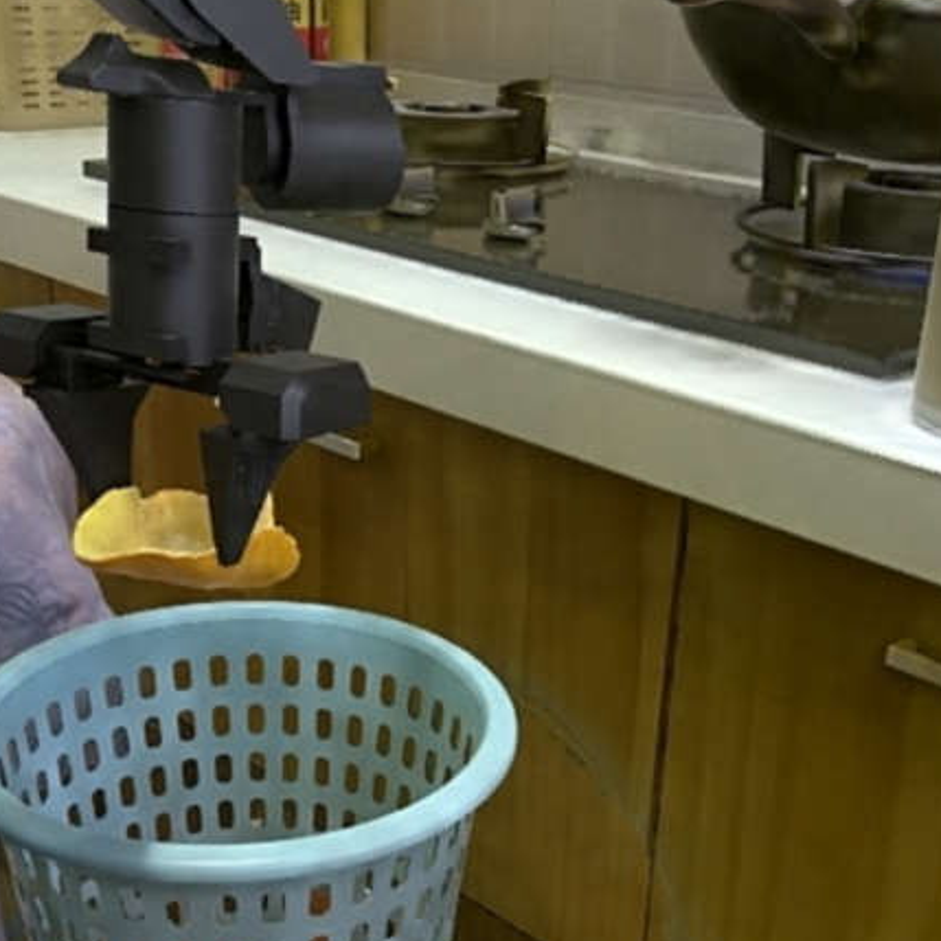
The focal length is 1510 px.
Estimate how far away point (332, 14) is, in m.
1.628
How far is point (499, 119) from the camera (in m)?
1.216
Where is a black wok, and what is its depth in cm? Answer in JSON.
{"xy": [797, 86], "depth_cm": 87.4}
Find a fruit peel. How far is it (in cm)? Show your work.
Pixel: (130, 545)
Edges: (72, 533), (295, 544)
Span in the image = sqrt((295 - 72)^2 + (544 - 533)^2) = 223 px
True span: about 10.4 cm
Distance = focal length * true span / span in the image = 1510 * 10.4 / 223 = 70.4 cm
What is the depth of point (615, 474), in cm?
80.2
